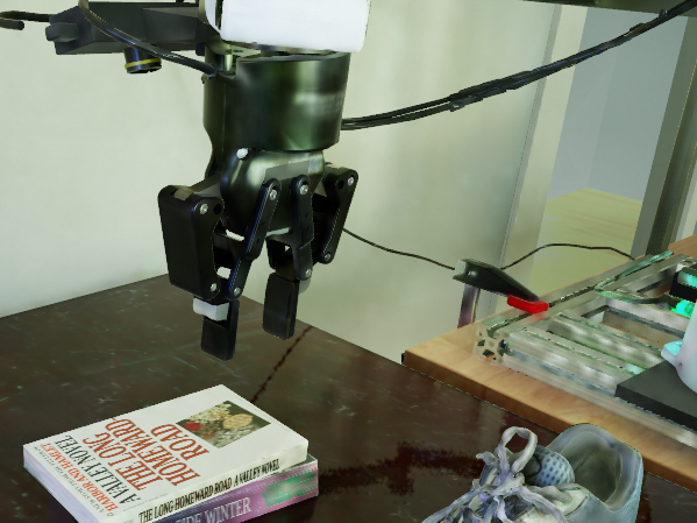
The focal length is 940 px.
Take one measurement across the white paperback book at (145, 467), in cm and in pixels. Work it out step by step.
True span ≈ 18.1 cm
Edge pixels: (53, 496), (284, 425)
Span in the image = √((284 − 53)² + (496 − 425)²) = 242 px
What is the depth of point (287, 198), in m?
0.523
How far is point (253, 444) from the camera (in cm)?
67.9
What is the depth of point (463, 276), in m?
1.062
